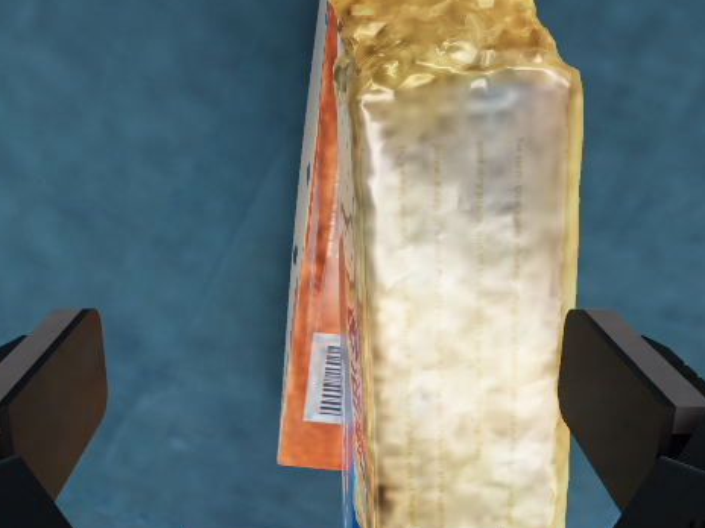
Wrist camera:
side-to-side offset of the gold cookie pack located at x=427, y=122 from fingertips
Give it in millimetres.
22 mm to the right

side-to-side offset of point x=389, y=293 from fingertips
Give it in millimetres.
14 mm to the right

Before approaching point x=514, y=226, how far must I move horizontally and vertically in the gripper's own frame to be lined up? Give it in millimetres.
44 mm to the right; 14 mm up

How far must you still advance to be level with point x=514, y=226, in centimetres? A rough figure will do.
3 cm

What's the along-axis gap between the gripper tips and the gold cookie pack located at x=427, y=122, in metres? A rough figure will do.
0.03 m

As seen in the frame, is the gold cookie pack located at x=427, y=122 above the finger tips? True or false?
true

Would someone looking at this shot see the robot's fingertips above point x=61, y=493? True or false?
true

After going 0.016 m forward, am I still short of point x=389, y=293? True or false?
true

